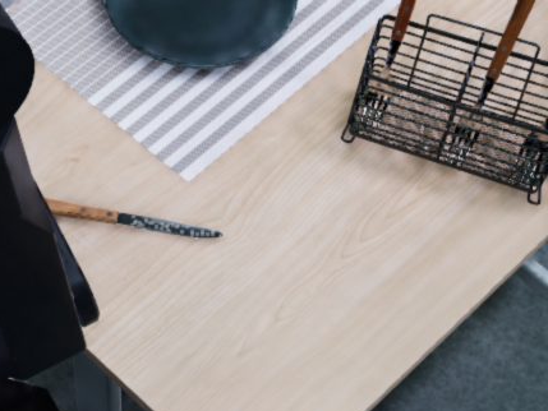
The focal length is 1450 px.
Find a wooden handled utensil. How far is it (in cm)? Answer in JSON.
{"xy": [512, 31], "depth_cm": 136.7}
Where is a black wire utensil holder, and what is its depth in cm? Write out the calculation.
Position in the image: (367, 65)
Endpoints: (442, 164), (484, 28)
Span in pixels = √((484 − 442)² + (164 − 28)²) = 142 px
Physical span ≈ 14.8 cm
Depth = focal length × physical span ÷ span in pixels = 1450 × 14.8 ÷ 142 = 151.1 cm
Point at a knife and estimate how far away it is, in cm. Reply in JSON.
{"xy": [83, 209], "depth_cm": 145.3}
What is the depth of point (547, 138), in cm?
142.8
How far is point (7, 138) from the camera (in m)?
0.998
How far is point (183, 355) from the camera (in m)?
1.381
